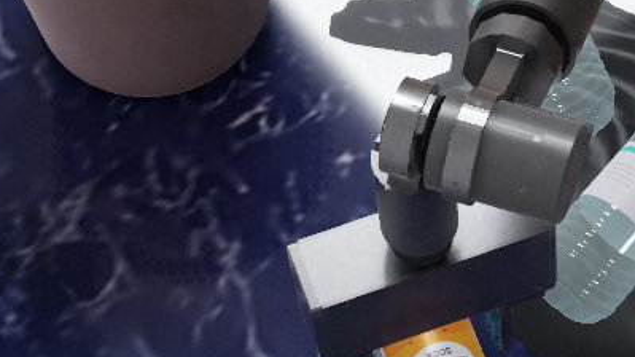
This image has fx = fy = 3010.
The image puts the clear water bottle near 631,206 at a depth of 6.1 ft.
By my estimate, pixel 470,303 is 5.6 ft from the camera.
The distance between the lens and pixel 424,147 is 5.0 ft.
